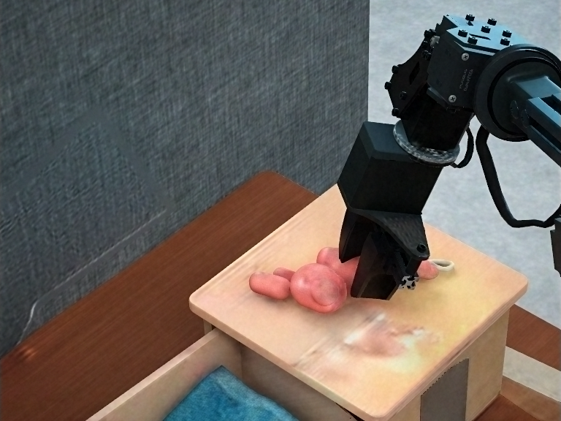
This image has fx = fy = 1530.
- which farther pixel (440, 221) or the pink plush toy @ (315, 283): pixel (440, 221)
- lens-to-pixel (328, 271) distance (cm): 92.8
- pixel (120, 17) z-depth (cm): 100.5
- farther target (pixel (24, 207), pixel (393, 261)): pixel (24, 207)
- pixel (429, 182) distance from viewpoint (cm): 86.8
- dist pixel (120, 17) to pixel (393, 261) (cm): 26.3
